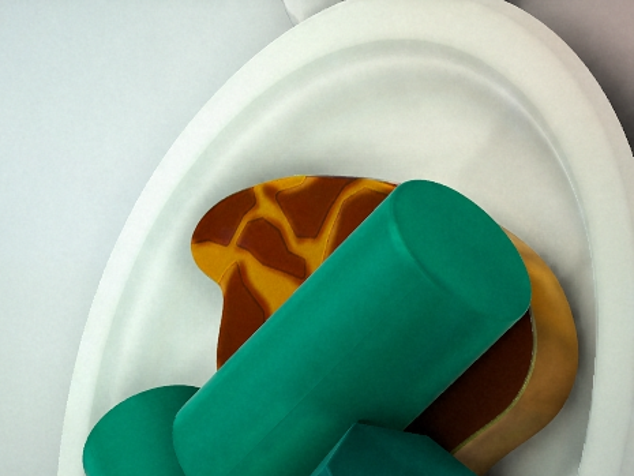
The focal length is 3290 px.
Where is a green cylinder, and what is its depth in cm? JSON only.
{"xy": [346, 317], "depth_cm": 51.4}
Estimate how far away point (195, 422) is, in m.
0.538
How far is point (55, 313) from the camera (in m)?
0.659
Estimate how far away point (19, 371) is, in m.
0.664
